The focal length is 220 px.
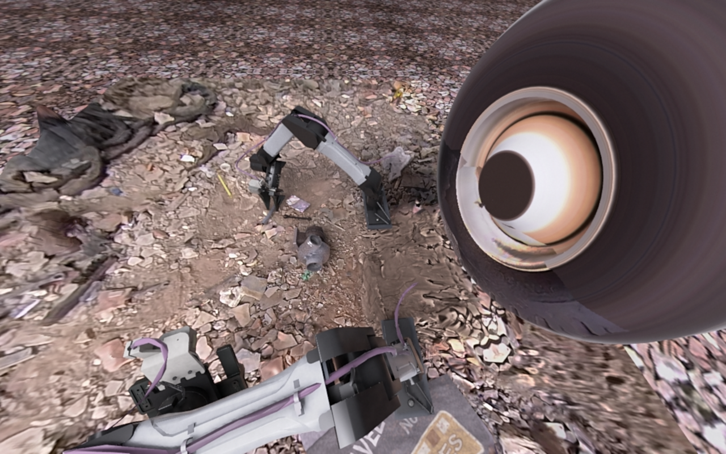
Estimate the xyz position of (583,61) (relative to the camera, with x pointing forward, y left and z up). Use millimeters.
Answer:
(390, -382, 288)

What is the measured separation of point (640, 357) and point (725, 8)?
93.7cm

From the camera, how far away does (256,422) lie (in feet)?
0.647

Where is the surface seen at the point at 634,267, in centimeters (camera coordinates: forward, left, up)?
(36.1, -43.6, -6.4)

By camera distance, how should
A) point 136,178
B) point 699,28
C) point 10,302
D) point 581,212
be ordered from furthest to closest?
point 136,178 > point 10,302 > point 581,212 > point 699,28

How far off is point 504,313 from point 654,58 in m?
0.703

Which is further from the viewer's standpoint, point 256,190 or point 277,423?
point 256,190

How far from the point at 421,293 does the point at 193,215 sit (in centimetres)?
96.8

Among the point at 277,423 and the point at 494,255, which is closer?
the point at 277,423

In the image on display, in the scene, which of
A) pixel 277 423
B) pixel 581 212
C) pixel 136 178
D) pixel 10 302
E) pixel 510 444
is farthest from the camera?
pixel 136 178

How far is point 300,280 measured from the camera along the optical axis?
831 millimetres

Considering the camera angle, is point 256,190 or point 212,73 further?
point 212,73

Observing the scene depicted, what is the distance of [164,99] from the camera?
1542mm

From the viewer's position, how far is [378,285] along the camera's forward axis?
2.490ft

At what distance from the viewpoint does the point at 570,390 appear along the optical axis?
0.662 metres

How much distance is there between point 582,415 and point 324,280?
2.806 ft

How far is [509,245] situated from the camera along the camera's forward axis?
686 mm

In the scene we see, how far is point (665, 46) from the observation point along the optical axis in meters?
0.300

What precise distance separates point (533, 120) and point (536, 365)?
0.711m

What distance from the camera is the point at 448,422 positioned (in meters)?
0.595

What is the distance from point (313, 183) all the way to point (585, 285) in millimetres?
1032

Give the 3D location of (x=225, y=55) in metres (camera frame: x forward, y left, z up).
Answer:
(2.019, 1.235, 1.541)

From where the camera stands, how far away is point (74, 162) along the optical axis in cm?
120.3
